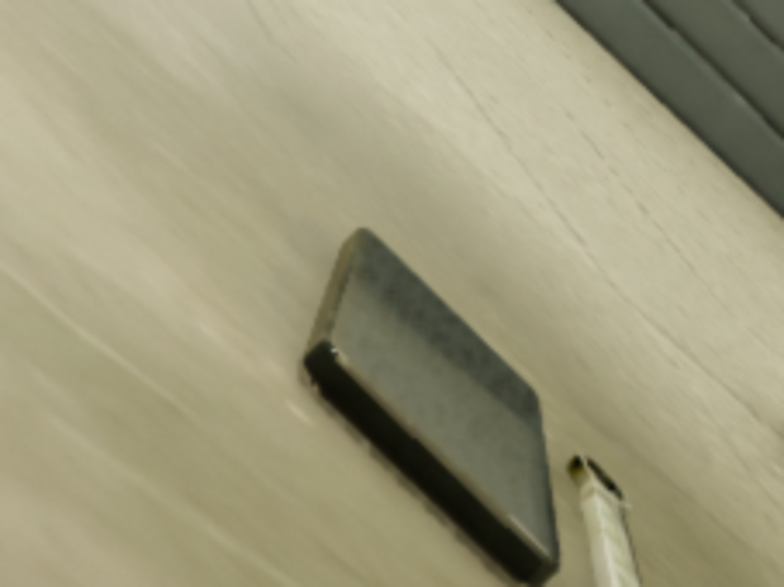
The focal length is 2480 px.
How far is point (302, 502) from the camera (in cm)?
49.9
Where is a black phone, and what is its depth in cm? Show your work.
Location: (450, 450)
Edges: (324, 290), (555, 521)
Size in the image = sqrt((555 - 324)^2 + (521 - 290)^2) = 327 px
Physical size: about 8.2 cm
Distance = focal length * physical size / size in the image = 2480 * 8.2 / 327 = 62.2 cm
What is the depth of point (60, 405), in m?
0.429
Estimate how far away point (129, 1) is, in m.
0.784
